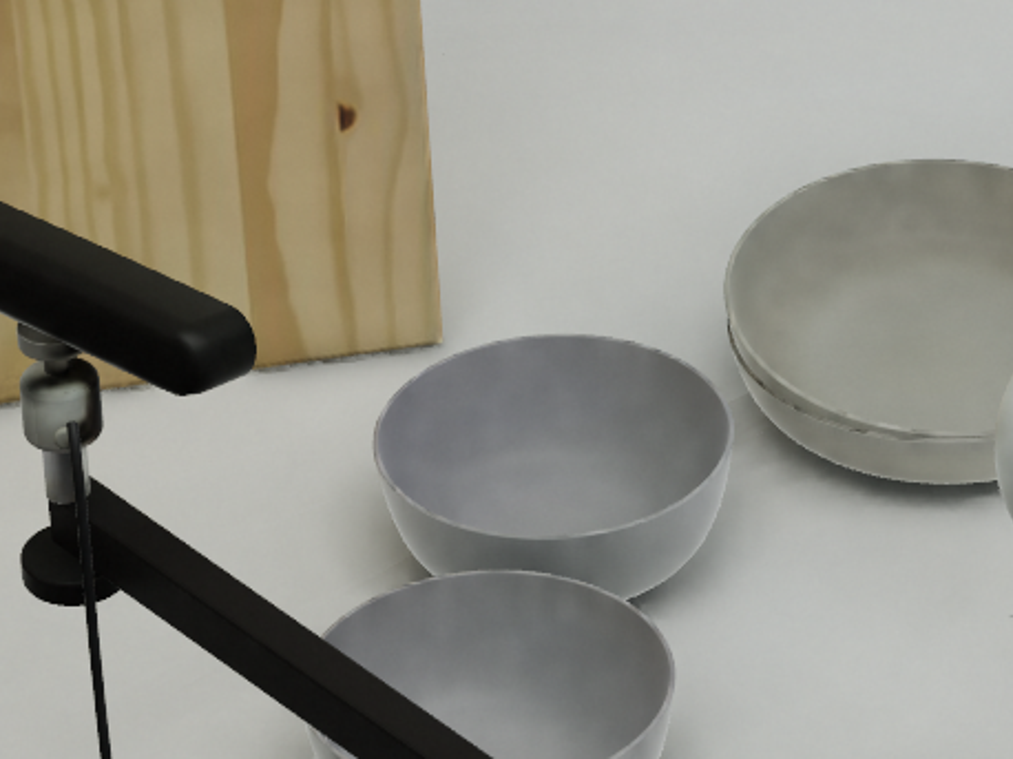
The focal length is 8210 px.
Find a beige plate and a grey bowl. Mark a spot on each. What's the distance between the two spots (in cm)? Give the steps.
Beige plate: pixel (907, 463), depth: about 387.4 cm
Grey bowl: pixel (514, 454), depth: about 391.6 cm
Offset across the image: about 18.7 cm
Depth offset = 391.6 - 387.4 = 4.2 cm
Distance = sqrt(offset across the image^2 + depth offset^2) = sqrt(18.7^2 + 4.2^2) = 19.2 cm
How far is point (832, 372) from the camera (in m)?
3.959
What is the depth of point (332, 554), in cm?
387.7
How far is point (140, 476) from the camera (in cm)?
393.8
